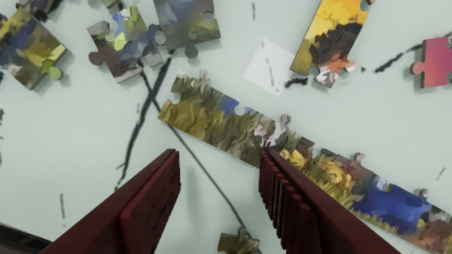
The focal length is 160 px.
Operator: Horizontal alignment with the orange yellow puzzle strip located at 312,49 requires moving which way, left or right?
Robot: To grasp the orange yellow puzzle strip located at 312,49, the jaws have to slide right.
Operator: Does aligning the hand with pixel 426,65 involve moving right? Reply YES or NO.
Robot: YES.
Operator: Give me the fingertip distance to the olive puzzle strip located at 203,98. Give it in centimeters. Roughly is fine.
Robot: Distance from the claw tips to the olive puzzle strip located at 203,98 is estimated at 4cm.
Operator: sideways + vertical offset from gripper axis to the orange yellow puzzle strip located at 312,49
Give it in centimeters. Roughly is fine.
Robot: The in-plane displacement from the gripper axis to the orange yellow puzzle strip located at 312,49 amounts to 5cm right and 6cm up.
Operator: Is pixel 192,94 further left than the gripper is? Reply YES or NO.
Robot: YES.
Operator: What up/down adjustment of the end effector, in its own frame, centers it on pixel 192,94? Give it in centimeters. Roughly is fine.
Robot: The gripper's vertical error to pixel 192,94, expressed in its own frame, is 4cm up.
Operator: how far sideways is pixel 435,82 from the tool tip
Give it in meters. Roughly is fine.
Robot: Seen from the wrist camera, pixel 435,82 is offset from the fingertips by 0.13m right.
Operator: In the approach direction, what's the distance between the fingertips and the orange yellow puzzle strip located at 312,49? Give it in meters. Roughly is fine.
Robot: Projected onto the approach axis, the distance from the fingertips to the orange yellow puzzle strip located at 312,49 comes to 0.02m.
